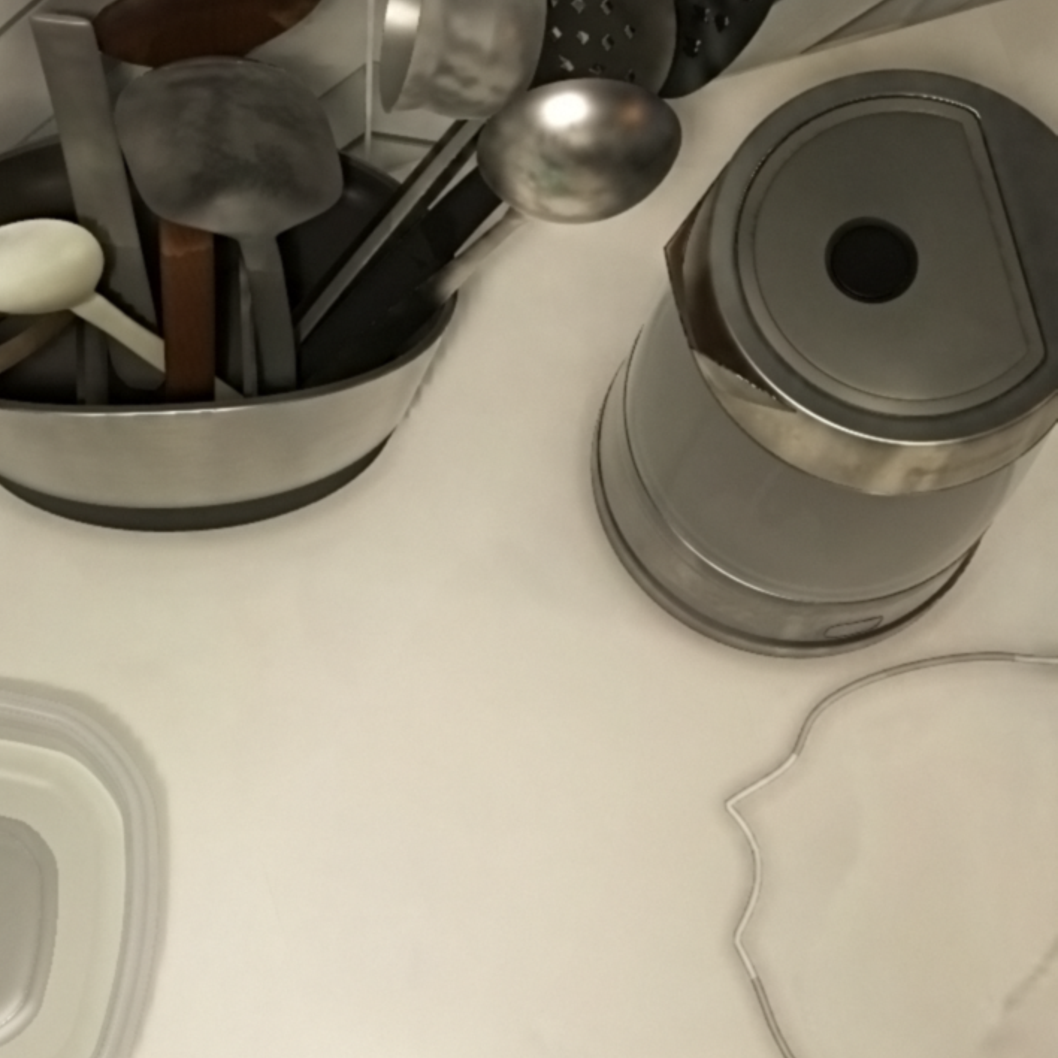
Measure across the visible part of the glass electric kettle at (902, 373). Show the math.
Real span ~ 13.3 cm
Endpoints: (662, 282), (1052, 430)
Span in the image = sqrt((1052 - 662)**2 + (430 - 282)**2) = 417 px
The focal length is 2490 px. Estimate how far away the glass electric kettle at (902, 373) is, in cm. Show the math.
Distance from the camera = focal length * real span / span in the image = 2490 * 13.3 / 417 = 79.4 cm
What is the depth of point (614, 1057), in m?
0.94
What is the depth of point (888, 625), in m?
0.97
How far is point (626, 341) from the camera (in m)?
1.02
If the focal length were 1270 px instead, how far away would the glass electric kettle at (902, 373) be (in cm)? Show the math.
Distance from the camera = focal length * real span / span in the image = 1270 * 13.3 / 417 = 40.5 cm
